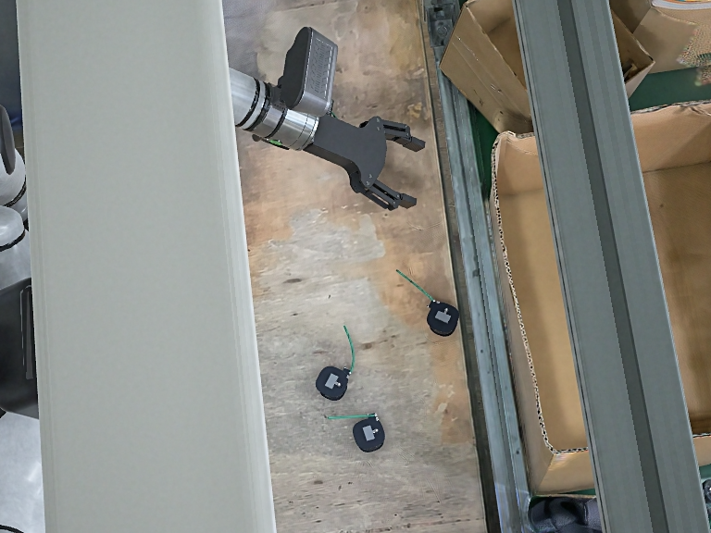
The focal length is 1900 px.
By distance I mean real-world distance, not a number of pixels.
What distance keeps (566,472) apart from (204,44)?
1225 millimetres

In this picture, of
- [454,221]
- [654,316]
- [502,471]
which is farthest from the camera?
[454,221]

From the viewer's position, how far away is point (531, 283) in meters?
2.219

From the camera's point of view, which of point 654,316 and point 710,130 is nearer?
point 654,316

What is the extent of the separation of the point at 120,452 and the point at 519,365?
131.6cm

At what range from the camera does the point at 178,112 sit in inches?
35.38

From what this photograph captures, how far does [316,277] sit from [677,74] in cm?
51.5

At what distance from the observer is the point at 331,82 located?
2038 millimetres

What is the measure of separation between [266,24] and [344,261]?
1.122ft

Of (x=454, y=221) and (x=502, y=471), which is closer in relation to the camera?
(x=502, y=471)

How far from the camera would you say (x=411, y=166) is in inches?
91.08

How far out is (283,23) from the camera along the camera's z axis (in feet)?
7.877

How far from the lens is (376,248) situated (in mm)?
2276

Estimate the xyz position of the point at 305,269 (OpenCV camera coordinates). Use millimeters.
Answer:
(-59, 4, 2272)

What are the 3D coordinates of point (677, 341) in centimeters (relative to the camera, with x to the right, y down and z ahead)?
(36.9, 8.7, 218.0)

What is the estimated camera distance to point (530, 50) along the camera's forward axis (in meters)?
0.853

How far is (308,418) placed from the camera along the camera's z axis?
220.2 centimetres

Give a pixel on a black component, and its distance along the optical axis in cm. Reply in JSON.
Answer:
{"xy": [371, 428], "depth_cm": 216.8}
